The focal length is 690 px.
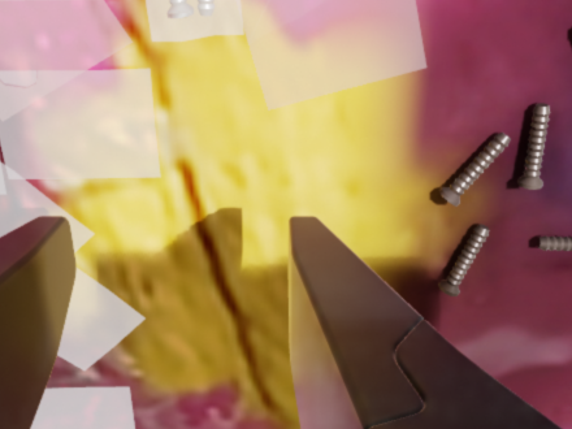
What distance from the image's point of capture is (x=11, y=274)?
0.082 meters

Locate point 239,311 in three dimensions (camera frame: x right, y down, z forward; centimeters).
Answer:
(-1.0, 2.0, 14.4)

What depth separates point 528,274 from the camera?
14.0 cm

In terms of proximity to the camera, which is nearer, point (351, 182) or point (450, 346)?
point (450, 346)

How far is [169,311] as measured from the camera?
0.144 metres

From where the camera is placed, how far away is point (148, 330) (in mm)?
146

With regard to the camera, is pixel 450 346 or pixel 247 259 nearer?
pixel 450 346

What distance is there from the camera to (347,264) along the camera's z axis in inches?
3.32

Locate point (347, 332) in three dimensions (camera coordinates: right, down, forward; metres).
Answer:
(0.006, 0.012, 0.068)

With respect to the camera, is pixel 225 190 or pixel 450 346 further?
pixel 225 190

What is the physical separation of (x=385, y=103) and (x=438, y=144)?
1.3 centimetres

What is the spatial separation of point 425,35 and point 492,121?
0.067 feet

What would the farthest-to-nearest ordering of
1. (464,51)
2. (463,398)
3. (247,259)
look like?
(247,259), (464,51), (463,398)

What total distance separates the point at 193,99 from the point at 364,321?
6.3cm

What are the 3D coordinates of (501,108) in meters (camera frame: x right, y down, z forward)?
(0.038, -0.019, 0.122)

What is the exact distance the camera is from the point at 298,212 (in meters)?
0.132

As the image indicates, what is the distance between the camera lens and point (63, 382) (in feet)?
0.504

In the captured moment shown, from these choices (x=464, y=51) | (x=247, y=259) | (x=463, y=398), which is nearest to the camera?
(x=463, y=398)

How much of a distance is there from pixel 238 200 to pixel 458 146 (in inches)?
1.64

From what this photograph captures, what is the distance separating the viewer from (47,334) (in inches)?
3.67

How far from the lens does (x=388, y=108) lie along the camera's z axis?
0.398ft

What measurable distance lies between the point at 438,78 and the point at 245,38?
3.4 cm
